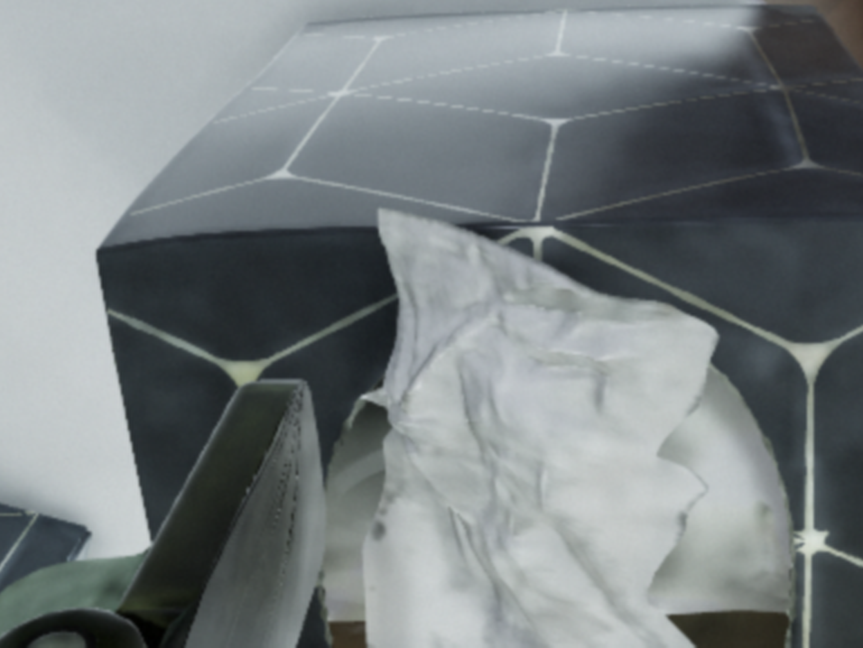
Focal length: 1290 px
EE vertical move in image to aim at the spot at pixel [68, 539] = down
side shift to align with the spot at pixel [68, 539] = left by 138 mm
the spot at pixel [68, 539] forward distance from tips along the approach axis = 148 mm
